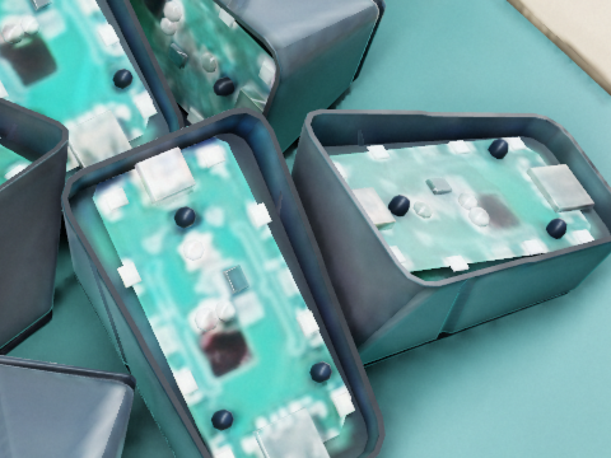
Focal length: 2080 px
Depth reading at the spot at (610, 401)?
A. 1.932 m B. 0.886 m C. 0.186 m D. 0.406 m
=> D
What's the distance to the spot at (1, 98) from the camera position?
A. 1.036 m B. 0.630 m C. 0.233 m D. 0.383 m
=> D
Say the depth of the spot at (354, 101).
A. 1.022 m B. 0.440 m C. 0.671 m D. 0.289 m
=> B
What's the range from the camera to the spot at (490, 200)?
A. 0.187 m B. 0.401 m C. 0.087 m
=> B
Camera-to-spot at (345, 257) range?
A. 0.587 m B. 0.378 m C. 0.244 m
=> B
